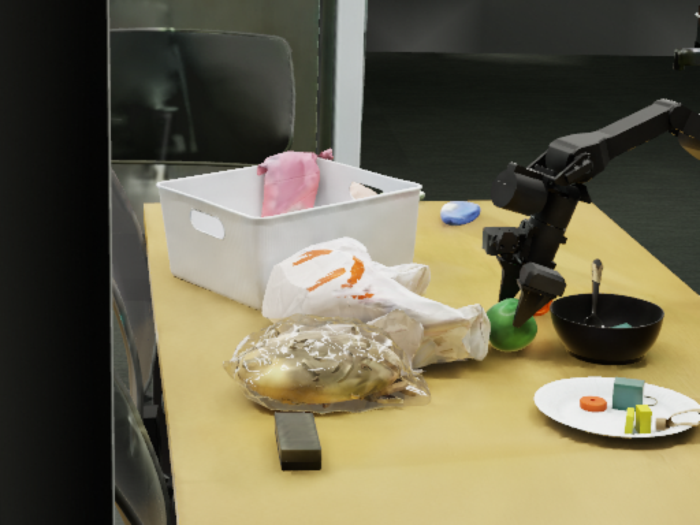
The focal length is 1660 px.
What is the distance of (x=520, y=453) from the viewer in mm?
2116

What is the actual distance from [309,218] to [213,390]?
0.446 meters

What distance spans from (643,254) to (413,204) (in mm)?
490

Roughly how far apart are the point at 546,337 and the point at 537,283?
0.209 metres

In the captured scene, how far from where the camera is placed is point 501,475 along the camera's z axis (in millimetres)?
2047

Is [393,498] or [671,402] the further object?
[671,402]

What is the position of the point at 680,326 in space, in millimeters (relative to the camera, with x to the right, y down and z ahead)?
(524, 101, 2640)

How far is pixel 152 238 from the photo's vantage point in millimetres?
3046

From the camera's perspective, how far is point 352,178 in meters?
2.950

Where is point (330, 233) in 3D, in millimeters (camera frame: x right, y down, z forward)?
(-32, -48, 2693)

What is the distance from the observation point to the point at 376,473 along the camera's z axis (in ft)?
6.693

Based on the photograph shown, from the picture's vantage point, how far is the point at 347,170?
9.692 feet

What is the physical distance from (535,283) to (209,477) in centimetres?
61.3

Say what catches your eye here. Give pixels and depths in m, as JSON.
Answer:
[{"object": "black bowl", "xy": [606, 339], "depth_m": 2.410}, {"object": "dark long block", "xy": [298, 429], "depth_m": 2.092}, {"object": "crumpled clear bag", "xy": [306, 365], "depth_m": 2.192}]

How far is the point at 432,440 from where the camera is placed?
214.7 cm

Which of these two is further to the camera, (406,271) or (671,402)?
(406,271)

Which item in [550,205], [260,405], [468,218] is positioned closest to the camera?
[260,405]

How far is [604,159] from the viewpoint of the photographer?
2437 mm
